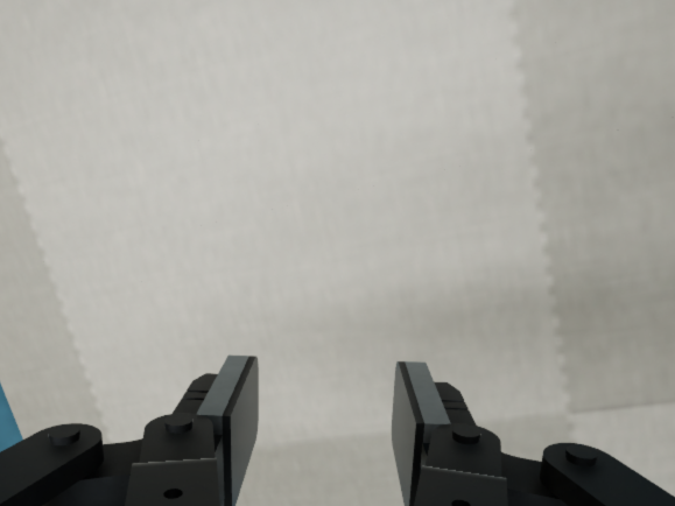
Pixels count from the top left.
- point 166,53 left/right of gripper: left
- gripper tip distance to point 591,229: 13 centimeters
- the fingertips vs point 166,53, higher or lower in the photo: lower
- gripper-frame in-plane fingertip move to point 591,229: right 9 centimeters / up 3 centimeters
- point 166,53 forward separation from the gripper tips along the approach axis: 11 centimeters
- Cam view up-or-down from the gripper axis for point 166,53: up
